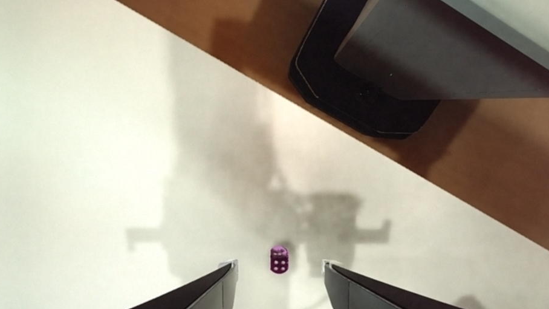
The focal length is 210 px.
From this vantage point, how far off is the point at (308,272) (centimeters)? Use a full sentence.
Judging by eye, the point at (308,272) is 15.0 centimeters from the camera.
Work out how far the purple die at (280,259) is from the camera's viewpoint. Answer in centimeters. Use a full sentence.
The distance from the camera to the purple die at (280,259) is 13.3 centimeters.
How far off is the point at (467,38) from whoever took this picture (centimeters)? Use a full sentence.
The estimated depth of the point at (467,38) from the camera is 34.8 centimeters.
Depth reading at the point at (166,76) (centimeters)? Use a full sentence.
The distance from the camera to the point at (166,76) is 12.0 centimeters.
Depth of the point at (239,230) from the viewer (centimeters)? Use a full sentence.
The depth of the point at (239,230) is 14.2 centimeters.
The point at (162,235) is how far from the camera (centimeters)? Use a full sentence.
The camera depth at the point at (162,235) is 14.0 centimeters.
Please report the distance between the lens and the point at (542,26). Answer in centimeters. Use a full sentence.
The distance between the lens and the point at (542,26) is 13.5 centimeters.
